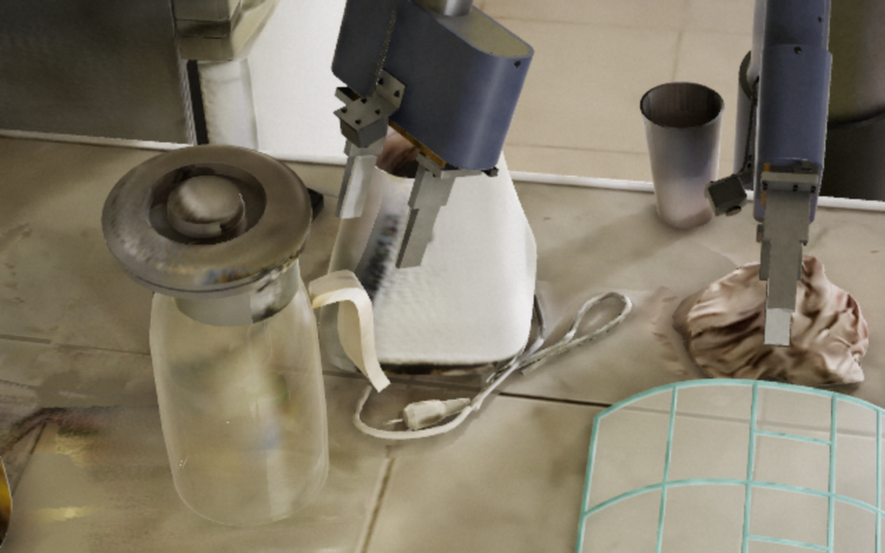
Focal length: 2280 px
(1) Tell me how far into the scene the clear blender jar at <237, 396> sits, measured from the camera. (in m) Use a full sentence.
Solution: The estimated depth of the clear blender jar at <237, 396> from the camera is 1.51 meters.
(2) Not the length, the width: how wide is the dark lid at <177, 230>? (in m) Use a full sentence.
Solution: The real width of the dark lid at <177, 230> is roughly 0.14 meters.
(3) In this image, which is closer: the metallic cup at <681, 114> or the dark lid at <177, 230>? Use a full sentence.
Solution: Between the metallic cup at <681, 114> and the dark lid at <177, 230>, the one closer to the camera is the dark lid.
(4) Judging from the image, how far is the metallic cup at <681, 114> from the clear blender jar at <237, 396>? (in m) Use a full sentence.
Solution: The metallic cup at <681, 114> and the clear blender jar at <237, 396> are 0.50 meters apart.
